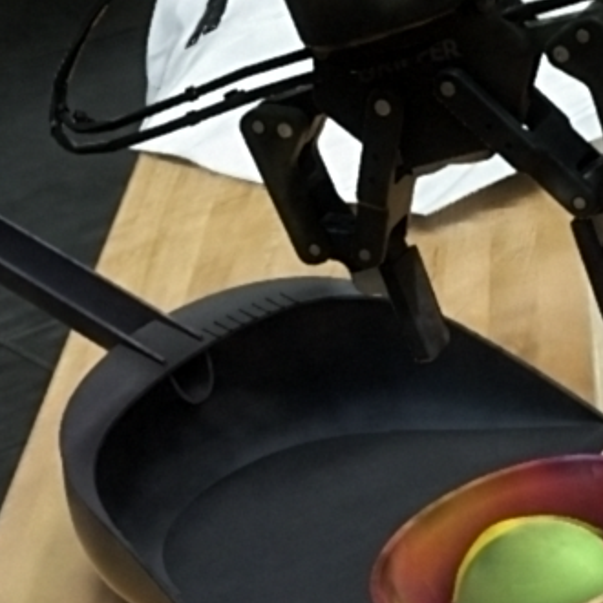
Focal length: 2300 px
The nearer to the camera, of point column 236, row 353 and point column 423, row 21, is point column 423, row 21.
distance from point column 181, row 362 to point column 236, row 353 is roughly 7.3 centimetres
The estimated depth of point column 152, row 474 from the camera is 111.0 centimetres.
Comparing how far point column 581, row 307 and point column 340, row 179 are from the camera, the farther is point column 340, row 179.
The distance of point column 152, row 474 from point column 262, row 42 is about 61.0 centimetres.
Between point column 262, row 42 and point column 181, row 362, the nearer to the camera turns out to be point column 181, row 362.
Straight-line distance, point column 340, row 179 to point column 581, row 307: 30.3 centimetres.
